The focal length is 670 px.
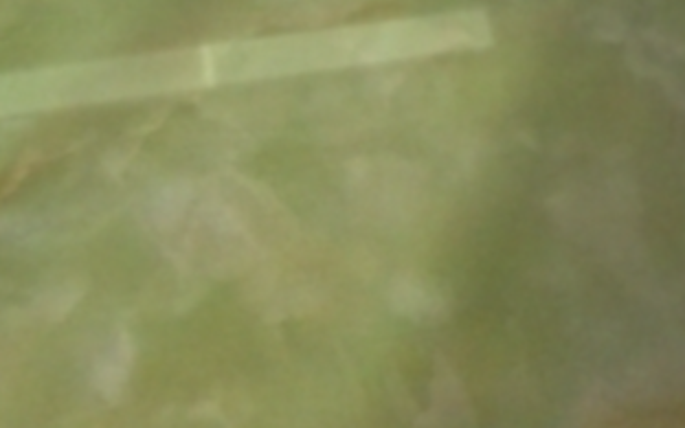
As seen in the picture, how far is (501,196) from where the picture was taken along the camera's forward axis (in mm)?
192

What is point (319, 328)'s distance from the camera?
183 millimetres

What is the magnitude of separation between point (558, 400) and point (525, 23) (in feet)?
0.34

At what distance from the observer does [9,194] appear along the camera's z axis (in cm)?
18.1

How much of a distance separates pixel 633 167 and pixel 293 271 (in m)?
0.10

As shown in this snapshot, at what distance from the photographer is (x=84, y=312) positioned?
17.9 cm

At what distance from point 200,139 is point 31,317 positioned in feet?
0.20

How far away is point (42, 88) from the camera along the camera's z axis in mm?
185

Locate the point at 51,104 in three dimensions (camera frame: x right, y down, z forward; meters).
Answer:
(-0.083, -0.032, 0.185)

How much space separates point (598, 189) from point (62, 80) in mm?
155

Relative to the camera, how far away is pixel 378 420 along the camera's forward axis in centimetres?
18.1

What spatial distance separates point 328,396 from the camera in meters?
0.18

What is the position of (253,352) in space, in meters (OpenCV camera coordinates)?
(-0.023, 0.034, 0.181)

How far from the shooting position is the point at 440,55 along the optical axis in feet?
0.64

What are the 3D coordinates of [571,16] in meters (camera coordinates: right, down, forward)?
(0.070, -0.061, 0.201)

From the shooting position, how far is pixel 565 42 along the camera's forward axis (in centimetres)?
20.0
